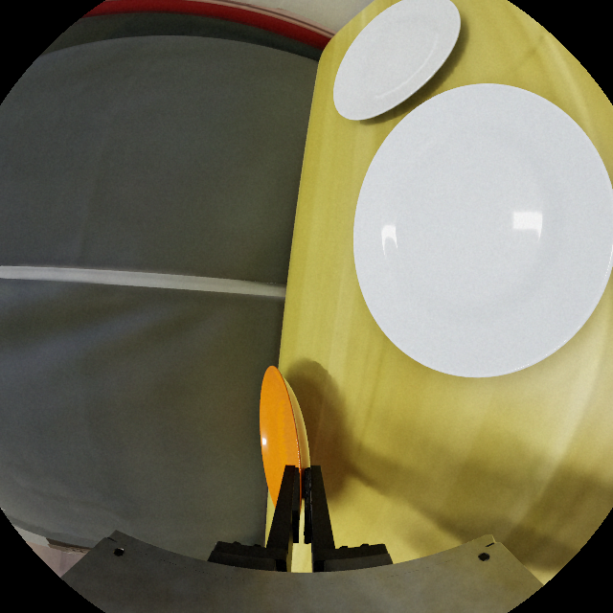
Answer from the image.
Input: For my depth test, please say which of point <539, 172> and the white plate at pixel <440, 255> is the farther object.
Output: The white plate at pixel <440, 255>.
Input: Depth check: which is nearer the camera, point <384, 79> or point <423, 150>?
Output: Point <423, 150>.
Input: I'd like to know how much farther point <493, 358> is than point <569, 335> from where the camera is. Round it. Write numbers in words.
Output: One inch.
